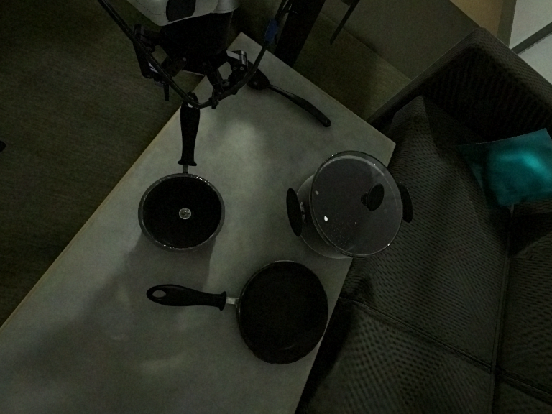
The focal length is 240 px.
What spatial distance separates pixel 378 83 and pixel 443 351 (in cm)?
136.7

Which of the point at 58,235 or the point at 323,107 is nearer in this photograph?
the point at 323,107

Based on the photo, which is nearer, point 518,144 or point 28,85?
point 518,144

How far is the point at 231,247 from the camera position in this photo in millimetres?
538

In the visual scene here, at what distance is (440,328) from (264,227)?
0.623m

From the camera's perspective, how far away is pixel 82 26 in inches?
38.61

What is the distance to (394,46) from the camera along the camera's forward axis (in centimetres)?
152.9

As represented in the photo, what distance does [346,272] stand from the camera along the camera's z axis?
610 millimetres

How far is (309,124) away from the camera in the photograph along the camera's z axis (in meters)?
0.668

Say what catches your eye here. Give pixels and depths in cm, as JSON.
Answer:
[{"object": "large black pot", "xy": [295, 210], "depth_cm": 48.2}, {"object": "small black saucepan", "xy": [190, 121], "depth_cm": 46.3}, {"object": "black frying pan", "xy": [292, 317], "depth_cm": 54.5}, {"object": "black cooking spoon", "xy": [261, 78], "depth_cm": 64.3}, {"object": "large clear glass lid", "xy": [364, 214], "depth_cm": 49.4}, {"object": "small glass lid", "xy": [188, 202], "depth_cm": 47.6}]

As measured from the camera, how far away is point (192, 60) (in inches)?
12.66

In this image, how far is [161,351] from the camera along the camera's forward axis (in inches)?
18.16

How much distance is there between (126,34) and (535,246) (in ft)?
3.951

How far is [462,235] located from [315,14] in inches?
34.65

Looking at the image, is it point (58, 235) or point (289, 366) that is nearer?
point (289, 366)

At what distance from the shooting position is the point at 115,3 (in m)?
1.041

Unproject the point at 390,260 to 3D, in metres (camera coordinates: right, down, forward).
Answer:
(0.342, 0.160, 0.712)

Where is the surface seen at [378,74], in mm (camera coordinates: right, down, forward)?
(616, -790, 1435)
